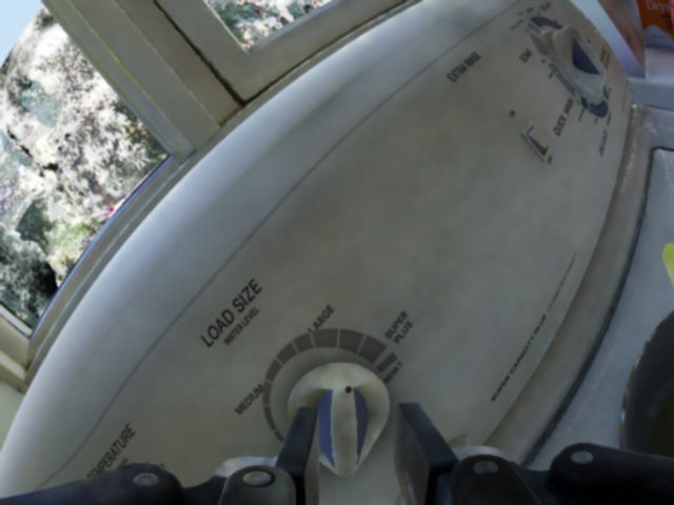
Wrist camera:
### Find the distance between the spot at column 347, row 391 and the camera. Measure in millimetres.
94 mm from the camera.

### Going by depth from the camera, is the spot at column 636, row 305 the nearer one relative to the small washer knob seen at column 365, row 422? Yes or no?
No.

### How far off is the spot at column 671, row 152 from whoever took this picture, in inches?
Close to 6.4 in.

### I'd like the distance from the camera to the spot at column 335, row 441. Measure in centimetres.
The depth is 8.9 cm.

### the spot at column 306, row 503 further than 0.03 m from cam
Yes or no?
Yes.

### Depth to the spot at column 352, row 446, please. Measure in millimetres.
Maybe 89 mm.

